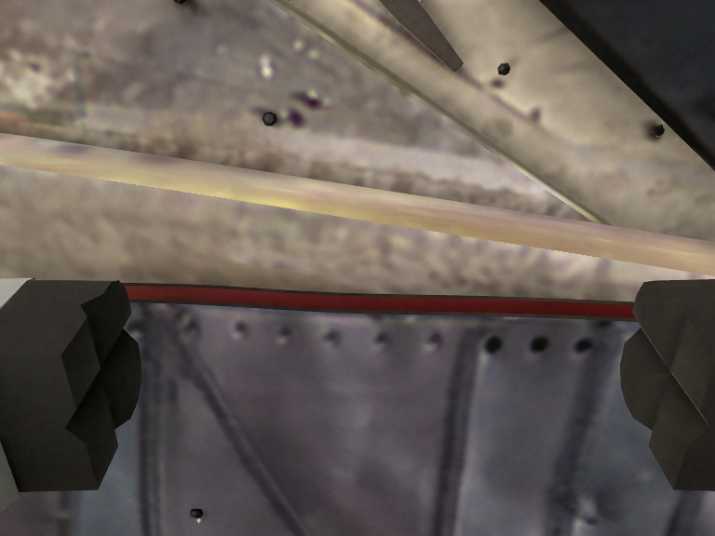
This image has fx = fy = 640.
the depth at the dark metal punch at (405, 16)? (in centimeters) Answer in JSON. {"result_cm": 14.7}
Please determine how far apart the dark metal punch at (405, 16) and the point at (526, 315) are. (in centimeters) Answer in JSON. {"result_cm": 7.5}
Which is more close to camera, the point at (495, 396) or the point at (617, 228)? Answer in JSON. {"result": "point at (495, 396)"}
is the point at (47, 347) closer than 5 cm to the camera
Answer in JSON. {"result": false}
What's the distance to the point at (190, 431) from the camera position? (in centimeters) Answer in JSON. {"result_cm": 14.2}
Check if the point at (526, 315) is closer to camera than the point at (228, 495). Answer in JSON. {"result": true}
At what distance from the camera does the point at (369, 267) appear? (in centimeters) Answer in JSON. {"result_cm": 14.0}
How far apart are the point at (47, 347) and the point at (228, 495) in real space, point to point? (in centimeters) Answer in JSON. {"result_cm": 10.0}
